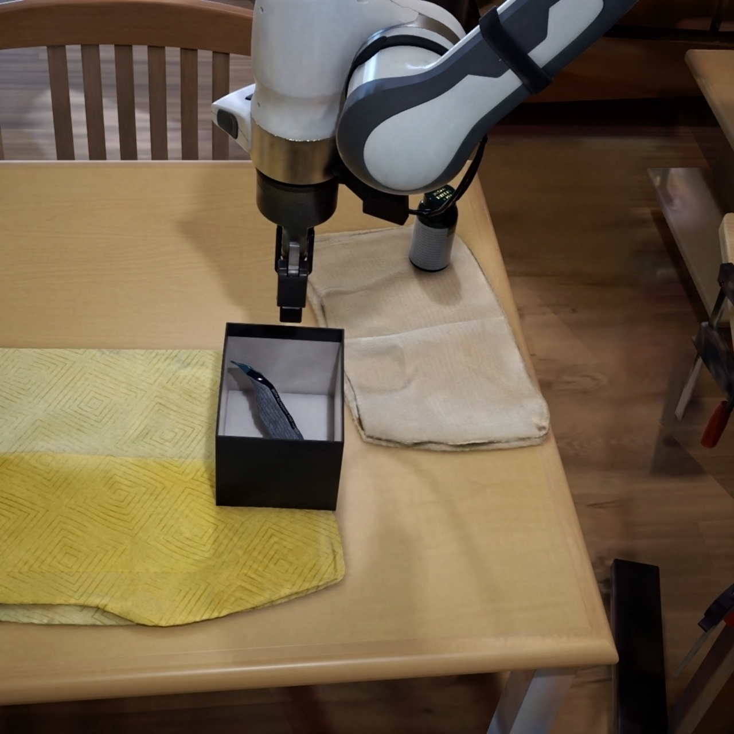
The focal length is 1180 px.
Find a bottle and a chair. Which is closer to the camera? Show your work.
Bottle: pixel (428, 237), depth ~ 139.1 cm
Chair: pixel (41, 15), depth ~ 159.1 cm
Comparison: 139.1 < 159.1
Closer: bottle
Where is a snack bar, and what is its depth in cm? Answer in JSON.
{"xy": [264, 392], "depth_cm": 118.5}
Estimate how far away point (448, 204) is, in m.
1.121
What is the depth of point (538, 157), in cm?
292.9
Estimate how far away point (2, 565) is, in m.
1.095
